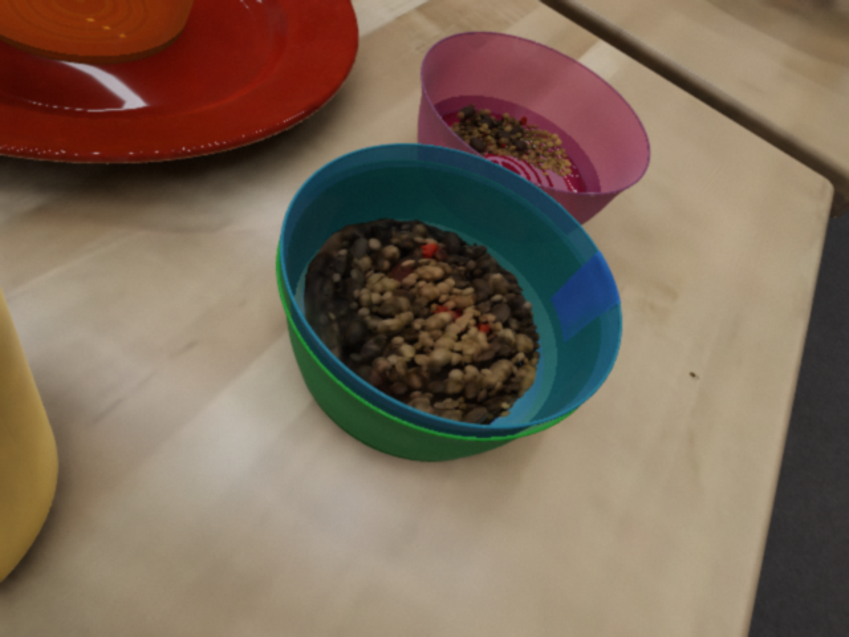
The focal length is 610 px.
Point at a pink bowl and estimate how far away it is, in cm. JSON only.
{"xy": [581, 96], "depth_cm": 33.4}
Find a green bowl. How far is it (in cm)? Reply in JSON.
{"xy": [411, 446], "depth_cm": 19.2}
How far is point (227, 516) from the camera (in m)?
0.190
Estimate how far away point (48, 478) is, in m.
0.166
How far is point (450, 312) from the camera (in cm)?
23.0
